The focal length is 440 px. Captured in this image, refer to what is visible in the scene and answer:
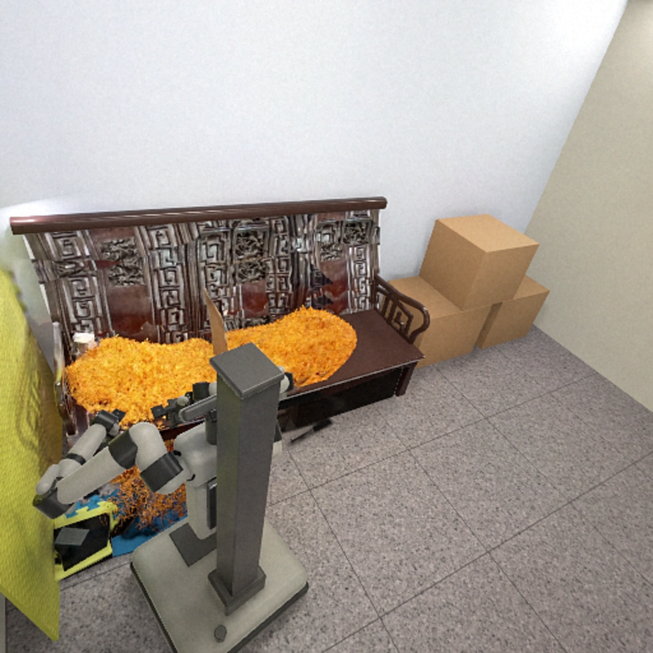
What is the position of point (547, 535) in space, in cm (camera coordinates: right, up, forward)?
(105.0, -98.9, 211.0)

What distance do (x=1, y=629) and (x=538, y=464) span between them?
245.9cm

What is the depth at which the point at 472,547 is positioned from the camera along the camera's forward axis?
200.3cm

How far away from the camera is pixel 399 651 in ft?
5.379

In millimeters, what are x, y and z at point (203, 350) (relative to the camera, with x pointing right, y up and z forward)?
(-599, -115, 2163)

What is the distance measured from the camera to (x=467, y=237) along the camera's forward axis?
2.672 m

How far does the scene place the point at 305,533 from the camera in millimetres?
1939

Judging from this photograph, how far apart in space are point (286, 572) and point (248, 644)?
0.252m

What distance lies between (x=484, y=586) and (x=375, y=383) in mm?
1070

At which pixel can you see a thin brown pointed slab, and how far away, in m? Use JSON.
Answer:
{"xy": [220, 332], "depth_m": 1.984}

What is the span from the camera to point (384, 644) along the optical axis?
5.409 ft

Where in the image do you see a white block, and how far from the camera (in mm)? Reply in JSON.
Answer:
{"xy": [82, 342], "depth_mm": 1963}

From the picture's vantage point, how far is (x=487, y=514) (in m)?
2.150

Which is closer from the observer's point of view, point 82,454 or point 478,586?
point 82,454

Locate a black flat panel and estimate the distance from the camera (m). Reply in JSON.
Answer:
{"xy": [75, 547], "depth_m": 1.697}

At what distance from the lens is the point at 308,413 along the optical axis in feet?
7.738

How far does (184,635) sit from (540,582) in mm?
1473

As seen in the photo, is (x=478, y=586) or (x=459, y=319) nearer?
(x=478, y=586)

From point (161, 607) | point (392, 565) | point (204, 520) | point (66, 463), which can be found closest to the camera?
point (66, 463)

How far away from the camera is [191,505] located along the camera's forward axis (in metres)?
1.317
